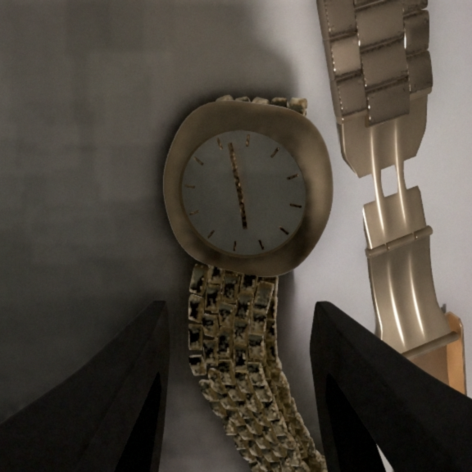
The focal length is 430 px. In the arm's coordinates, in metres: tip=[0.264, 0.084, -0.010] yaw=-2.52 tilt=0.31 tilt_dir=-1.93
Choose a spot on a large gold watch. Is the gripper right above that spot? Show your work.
Large gold watch: pixel (366, 59)
Going straight down, the gripper lands at: (235, 314)
Gap right in the picture ~ 0.028 m
Gap up in the picture ~ 0.053 m
Picture right, in the arm's axes = (cos(yaw), sin(yaw)) = (cos(-2.52), sin(-2.52)) = (-0.813, -0.582)
Picture up, in the arm's axes = (-sin(yaw), cos(yaw)) = (0.582, -0.813)
Move = gap right * picture right + gap up * picture up = 0.028 * (-0.813, -0.582) + 0.053 * (0.582, -0.813) = (0.008, -0.059) m
Target = tip + move = (0.264, 0.084) + (0.008, -0.059) = (0.272, 0.025) m
Distance to move = sqrt(0.008**2 + (-0.059)**2) = 0.060 m
Lined up (within 0.02 m)? 0.060 >= 0.02, so no
